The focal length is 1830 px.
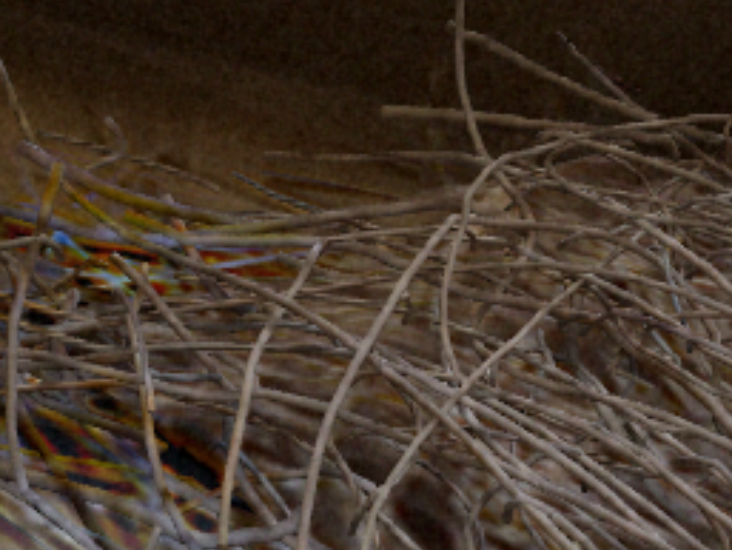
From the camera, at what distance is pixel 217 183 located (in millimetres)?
621

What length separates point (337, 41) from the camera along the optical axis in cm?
69.3

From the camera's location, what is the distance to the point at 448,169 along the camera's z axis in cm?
65.7

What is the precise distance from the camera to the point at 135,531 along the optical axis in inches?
18.47

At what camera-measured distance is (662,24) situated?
668 mm
